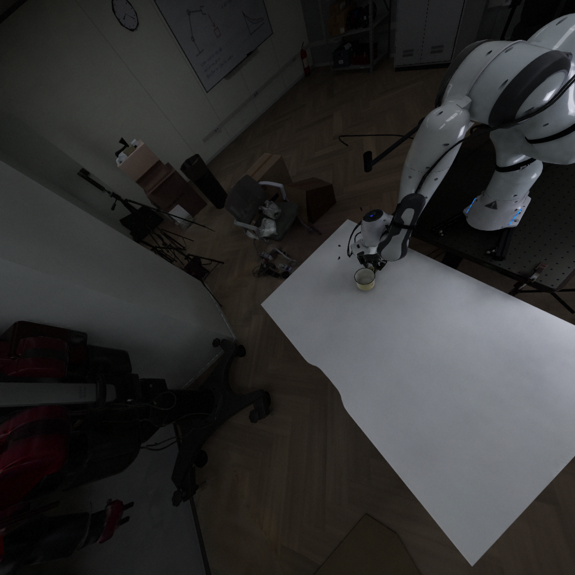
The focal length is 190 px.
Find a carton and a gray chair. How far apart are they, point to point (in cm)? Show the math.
Carton: at (318, 201), depth: about 216.0 cm
Gray chair: at (242, 191), depth: about 191.6 cm
Difference in the image plane: about 80.6 cm
Depth difference = 216.0 - 191.6 = 24.4 cm
Total distance = sqrt(difference in the image plane^2 + depth difference^2) = sqrt(80.6^2 + 24.4^2) = 84.2 cm
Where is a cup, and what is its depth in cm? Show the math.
Position in the image: (365, 278)
Edge pixels: (363, 267), (367, 290)
Apparent span = sqrt((367 - 363)^2 + (290 - 267)^2) = 23 px
Real span: about 11.8 cm
Distance = focal length * real span / apparent span = 190 * 11.8 / 23 = 97.5 cm
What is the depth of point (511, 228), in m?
0.77
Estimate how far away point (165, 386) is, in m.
1.19
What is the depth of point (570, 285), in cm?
123.5
